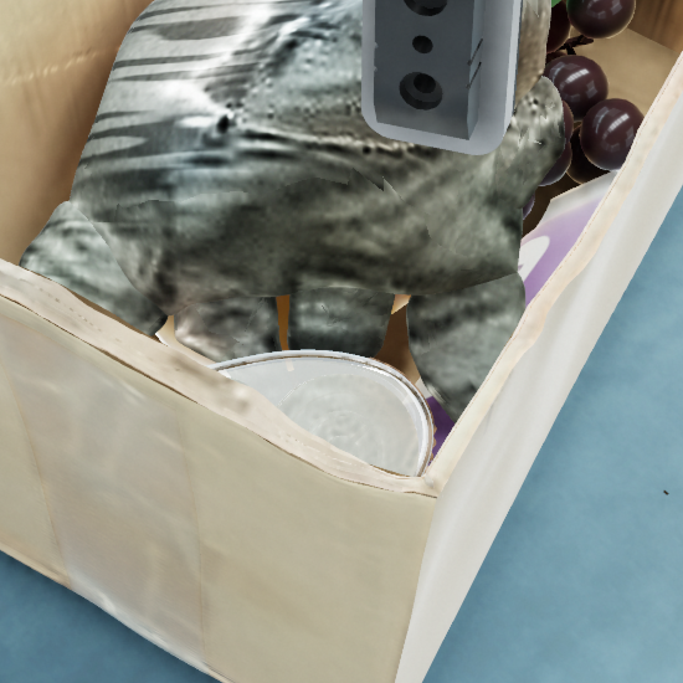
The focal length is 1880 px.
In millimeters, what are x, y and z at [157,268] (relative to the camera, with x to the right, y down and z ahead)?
(-41, -16, 420)

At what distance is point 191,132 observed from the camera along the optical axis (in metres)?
0.41

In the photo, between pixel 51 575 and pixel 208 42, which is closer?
pixel 208 42

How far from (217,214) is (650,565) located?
147 mm

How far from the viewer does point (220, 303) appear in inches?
16.79

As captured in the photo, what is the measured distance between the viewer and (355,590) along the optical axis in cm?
35.6

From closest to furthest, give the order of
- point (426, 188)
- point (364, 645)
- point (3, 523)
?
point (364, 645), point (426, 188), point (3, 523)

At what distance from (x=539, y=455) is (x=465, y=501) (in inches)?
5.07

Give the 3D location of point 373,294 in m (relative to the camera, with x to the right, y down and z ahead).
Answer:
(0.007, -0.010, 0.422)

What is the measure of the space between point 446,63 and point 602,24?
23.1 centimetres

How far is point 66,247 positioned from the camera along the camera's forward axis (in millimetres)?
429

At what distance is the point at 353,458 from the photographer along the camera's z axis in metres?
0.31

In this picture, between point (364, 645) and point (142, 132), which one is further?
point (142, 132)

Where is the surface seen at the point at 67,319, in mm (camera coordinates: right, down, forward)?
(-46, -4, 319)

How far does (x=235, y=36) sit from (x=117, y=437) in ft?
0.35

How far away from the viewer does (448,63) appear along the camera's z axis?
0.26m

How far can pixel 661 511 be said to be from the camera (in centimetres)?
47.7

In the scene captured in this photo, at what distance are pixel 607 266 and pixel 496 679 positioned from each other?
103 mm

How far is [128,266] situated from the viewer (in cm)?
42.3

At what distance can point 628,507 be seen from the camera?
1.564ft

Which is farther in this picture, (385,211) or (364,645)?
(385,211)

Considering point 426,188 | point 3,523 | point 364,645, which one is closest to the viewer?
point 364,645

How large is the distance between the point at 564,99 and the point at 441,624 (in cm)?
14.3
